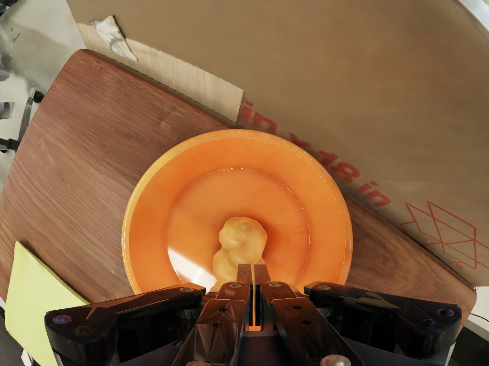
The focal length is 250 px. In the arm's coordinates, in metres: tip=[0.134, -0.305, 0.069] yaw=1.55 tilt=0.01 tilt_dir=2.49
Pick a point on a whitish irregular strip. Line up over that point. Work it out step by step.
Whitish irregular strip: pixel (118, 40)
Where the gripper would land: (250, 265)
Error right in the image ≈ -0.124 m
Error up in the image ≈ 0.194 m
Image right, in the arm's axes = (cos(yaw), sin(yaw)) = (cos(1.55), sin(1.55)) = (0.021, 1.000)
Image up, in the arm's axes = (-sin(yaw), cos(yaw)) = (-1.000, 0.021)
Move = error right · image right + error up · image up = -0.124 · (0.021, 1.000) + 0.194 · (-1.000, 0.021) = (-0.197, -0.120) m
Target = tip + move = (0.134, -0.305) + (-0.197, -0.120) = (-0.063, -0.425) m
Distance to move = √((-0.197)² + (-0.120)²) = 0.231 m
Lined up before moving (within 0.02 m)? 0.231 ≥ 0.02, so no
